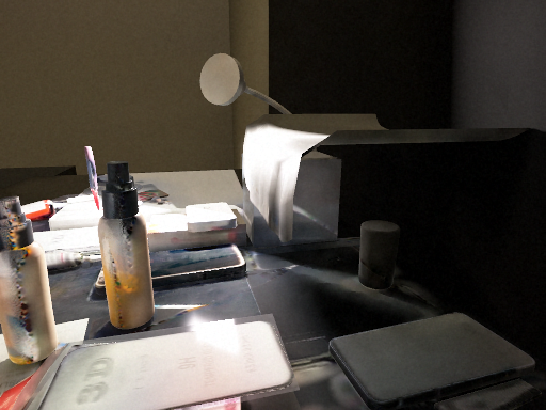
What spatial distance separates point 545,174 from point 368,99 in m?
0.283

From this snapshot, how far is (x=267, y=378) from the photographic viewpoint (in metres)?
0.203

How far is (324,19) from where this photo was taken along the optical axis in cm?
62.7

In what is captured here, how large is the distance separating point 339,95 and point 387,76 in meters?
0.149

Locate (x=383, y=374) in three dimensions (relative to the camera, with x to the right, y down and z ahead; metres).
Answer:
(0.080, 0.122, 0.239)

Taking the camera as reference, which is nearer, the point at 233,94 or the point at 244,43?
the point at 233,94

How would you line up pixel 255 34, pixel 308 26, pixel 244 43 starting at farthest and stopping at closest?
pixel 244 43 → pixel 255 34 → pixel 308 26

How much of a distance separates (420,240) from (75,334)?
14.71 inches

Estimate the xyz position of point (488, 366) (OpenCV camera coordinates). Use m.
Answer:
(0.160, 0.120, 0.247)

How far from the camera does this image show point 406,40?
1.311 ft

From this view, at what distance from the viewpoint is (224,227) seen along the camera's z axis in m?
0.461

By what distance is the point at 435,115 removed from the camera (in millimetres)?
361

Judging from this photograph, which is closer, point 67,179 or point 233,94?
point 233,94

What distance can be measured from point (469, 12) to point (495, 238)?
211mm

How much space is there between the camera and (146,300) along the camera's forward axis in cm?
30.5

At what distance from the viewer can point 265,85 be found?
1.226m

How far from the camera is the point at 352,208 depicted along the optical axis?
22.26 inches
